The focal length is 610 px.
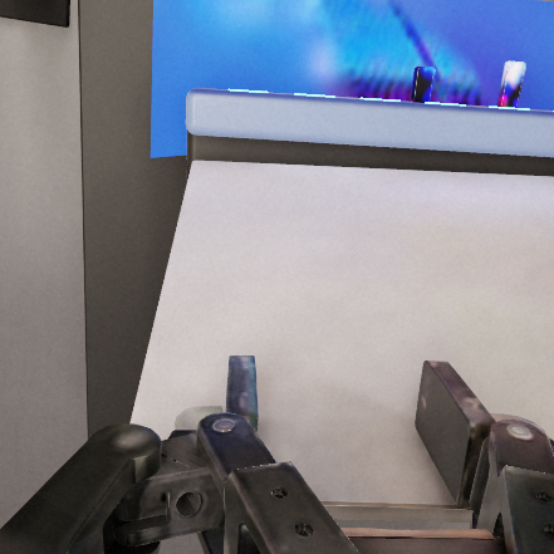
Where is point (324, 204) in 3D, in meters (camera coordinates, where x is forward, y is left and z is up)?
(0.320, -0.025, 0.037)

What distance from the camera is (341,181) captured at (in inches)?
13.86

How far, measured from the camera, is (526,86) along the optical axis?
1.303 ft

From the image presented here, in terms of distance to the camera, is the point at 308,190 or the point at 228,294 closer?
the point at 228,294

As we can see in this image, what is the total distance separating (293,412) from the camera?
0.176 metres

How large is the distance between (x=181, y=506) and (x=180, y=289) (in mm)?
122

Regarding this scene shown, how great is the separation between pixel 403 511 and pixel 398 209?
199 mm

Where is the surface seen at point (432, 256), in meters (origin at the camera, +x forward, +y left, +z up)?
(0.274, -0.069, 0.008)

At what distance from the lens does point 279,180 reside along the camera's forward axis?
1.140 ft

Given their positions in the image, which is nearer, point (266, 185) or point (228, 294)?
point (228, 294)

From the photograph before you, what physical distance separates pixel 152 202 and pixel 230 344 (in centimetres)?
22.5

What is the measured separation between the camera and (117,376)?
44.4 centimetres

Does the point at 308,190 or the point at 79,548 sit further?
the point at 308,190

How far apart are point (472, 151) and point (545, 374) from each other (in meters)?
0.208

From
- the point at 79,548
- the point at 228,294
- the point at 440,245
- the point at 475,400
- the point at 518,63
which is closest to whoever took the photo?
the point at 79,548

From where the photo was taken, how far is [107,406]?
45.2 centimetres

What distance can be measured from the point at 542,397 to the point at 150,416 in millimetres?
121

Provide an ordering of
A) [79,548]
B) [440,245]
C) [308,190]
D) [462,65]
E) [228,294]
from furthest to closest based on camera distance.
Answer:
[462,65], [308,190], [440,245], [228,294], [79,548]

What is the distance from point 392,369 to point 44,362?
1.380 feet

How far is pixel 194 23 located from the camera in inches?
14.73

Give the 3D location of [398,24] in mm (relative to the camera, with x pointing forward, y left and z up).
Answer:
(381, -73, 152)

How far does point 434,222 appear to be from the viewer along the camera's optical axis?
30.8 centimetres

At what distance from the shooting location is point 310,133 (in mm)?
365
